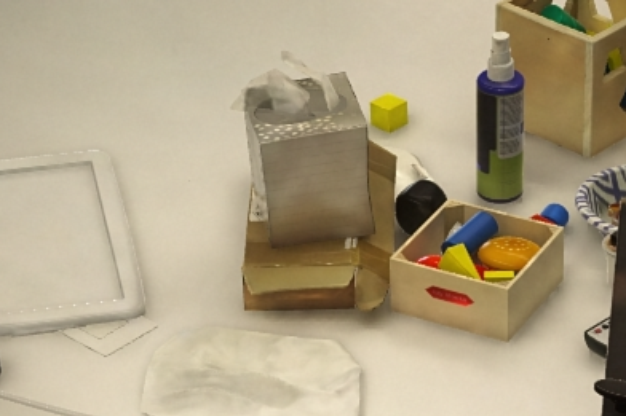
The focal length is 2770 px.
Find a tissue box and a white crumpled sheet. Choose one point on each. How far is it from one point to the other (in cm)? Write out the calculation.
Tissue box: pixel (307, 198), depth: about 276.5 cm
White crumpled sheet: pixel (305, 381), depth: about 269.1 cm
Offset in the image plane: about 18.7 cm
Depth offset = 276.5 - 269.1 = 7.4 cm
Straight-line distance = sqrt(offset in the image plane^2 + depth offset^2) = sqrt(18.7^2 + 7.4^2) = 20.1 cm
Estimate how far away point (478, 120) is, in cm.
291.2
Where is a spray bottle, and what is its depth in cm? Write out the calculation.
Pixel: (491, 149)
Edges: (475, 137), (523, 137)
Span in the image = 523 - 475 = 48 px
Real span: about 5.0 cm
Distance = focal length * real span / span in the image = 2770 * 5.0 / 48 = 288.5 cm
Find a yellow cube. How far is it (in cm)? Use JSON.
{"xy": [392, 109], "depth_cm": 306.8}
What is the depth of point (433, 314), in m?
2.77
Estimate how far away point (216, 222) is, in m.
2.94
